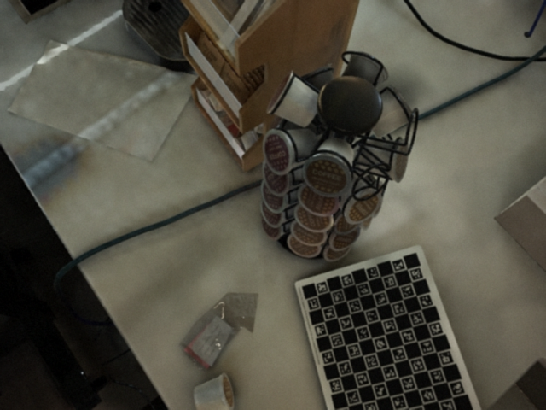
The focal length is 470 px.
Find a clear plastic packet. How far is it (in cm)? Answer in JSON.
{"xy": [228, 308], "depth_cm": 70.1}
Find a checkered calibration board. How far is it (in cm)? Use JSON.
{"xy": [357, 325], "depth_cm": 69.2}
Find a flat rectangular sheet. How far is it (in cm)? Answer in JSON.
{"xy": [52, 96], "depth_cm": 84.8}
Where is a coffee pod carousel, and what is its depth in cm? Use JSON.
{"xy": [355, 110], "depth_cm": 46.1}
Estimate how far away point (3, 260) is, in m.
1.504
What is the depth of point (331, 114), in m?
0.460
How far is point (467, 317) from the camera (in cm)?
73.1
